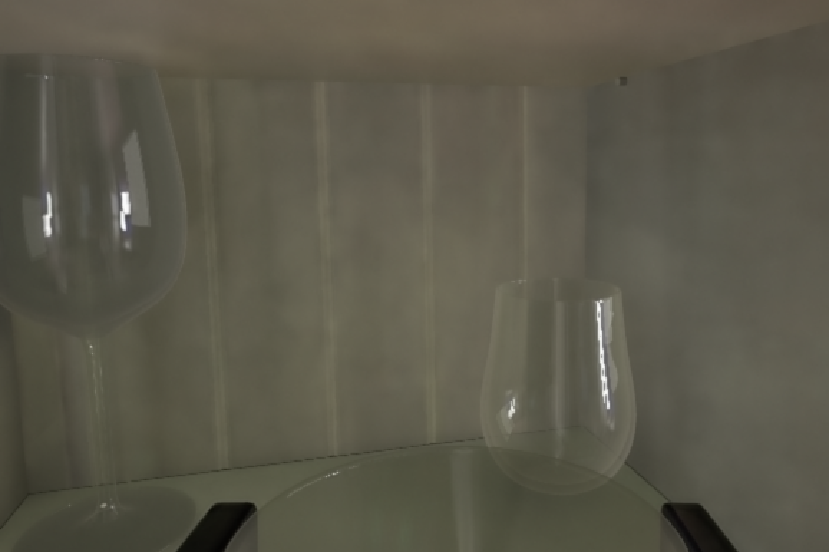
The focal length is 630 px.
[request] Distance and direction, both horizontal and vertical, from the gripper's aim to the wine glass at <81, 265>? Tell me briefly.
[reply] Go 160 millimeters to the left and 33 millimeters up.
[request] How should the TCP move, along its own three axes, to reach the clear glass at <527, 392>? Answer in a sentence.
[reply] The gripper should go 36 millimeters to the right, 41 millimeters down and 206 millimeters forward.
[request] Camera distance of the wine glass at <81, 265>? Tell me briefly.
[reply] I'd say 268 millimeters.
